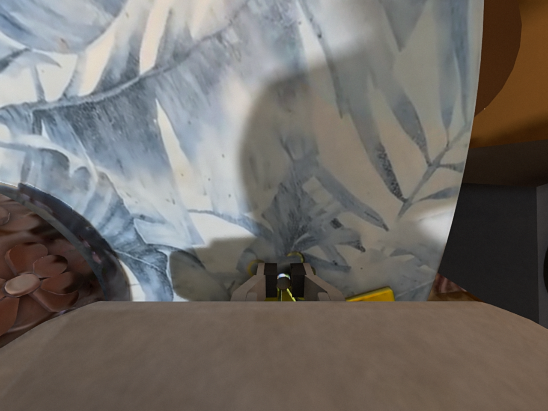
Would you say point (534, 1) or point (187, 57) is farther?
point (534, 1)

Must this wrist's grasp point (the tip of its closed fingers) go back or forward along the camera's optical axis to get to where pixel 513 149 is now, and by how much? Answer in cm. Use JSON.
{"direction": "forward", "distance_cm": 6.6}

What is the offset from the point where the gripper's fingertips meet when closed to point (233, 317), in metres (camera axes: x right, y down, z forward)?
(-0.024, -0.006, -0.062)

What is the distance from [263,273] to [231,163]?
0.078 meters

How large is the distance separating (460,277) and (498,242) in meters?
0.077

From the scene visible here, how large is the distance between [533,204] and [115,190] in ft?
0.999

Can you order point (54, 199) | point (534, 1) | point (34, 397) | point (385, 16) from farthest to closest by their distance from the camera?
point (534, 1) → point (54, 199) → point (385, 16) → point (34, 397)

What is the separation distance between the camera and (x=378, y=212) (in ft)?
0.380

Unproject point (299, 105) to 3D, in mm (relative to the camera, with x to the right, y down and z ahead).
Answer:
(16, -64, 101)

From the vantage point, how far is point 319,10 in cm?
9.1

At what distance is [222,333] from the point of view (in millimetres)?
58

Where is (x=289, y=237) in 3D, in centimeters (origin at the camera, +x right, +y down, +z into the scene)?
(1.2, 2.4, 12.0)

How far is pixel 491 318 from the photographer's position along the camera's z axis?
65 mm

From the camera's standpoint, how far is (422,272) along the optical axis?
126mm

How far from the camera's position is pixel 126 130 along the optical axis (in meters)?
0.105

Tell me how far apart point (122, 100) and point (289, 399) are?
0.166m

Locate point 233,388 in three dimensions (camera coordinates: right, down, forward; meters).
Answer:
(-0.011, 0.051, 0.044)

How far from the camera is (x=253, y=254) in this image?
12.3 centimetres

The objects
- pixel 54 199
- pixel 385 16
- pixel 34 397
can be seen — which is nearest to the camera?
pixel 34 397

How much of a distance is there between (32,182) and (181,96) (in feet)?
0.407

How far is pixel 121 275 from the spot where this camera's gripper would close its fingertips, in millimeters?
129

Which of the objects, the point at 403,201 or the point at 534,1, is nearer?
the point at 403,201

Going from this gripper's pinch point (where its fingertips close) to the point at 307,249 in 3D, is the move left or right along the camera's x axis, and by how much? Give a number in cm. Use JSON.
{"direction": "right", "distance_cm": 1.8}

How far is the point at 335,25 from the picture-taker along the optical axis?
0.092 m

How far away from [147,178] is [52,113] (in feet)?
0.226

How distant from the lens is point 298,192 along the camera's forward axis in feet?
0.370
